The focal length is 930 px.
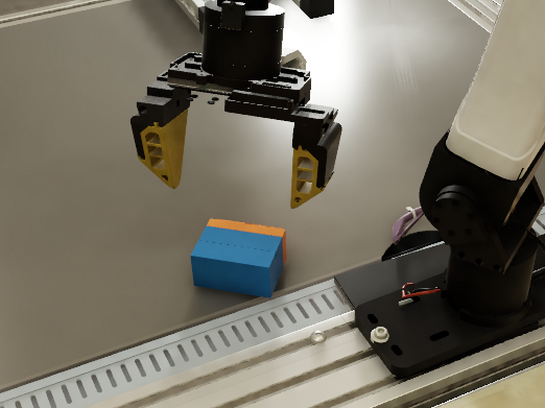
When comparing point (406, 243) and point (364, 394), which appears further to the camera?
point (406, 243)

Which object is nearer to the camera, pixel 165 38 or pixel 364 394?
pixel 364 394

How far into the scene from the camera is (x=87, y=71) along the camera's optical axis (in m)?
1.00

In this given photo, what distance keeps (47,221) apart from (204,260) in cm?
16.7

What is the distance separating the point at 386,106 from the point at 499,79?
37.2 cm

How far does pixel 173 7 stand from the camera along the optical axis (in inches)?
43.57

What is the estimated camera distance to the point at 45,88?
97.5 centimetres

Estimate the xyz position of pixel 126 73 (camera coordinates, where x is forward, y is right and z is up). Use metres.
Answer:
(0.996, -0.153, 0.137)

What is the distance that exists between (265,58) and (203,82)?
4.7 centimetres

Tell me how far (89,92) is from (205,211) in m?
0.23

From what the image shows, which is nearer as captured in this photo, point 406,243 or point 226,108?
point 226,108

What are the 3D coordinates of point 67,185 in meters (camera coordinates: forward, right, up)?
(0.851, -0.185, 0.017)

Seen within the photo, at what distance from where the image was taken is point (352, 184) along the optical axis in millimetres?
846

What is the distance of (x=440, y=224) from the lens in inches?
24.86

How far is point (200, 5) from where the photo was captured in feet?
3.40

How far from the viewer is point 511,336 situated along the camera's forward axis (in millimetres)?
699

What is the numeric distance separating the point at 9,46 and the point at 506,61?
25.54 inches

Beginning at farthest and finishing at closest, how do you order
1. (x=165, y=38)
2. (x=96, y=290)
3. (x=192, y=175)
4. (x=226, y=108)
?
(x=165, y=38) > (x=192, y=175) > (x=96, y=290) > (x=226, y=108)

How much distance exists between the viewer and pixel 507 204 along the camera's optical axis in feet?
2.00

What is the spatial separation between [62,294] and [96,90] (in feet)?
0.97

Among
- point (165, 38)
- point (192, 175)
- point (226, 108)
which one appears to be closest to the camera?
point (226, 108)

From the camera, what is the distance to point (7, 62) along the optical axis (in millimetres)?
1016

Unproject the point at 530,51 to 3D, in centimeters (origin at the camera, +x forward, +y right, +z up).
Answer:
(55.0, 15.3, 9.0)
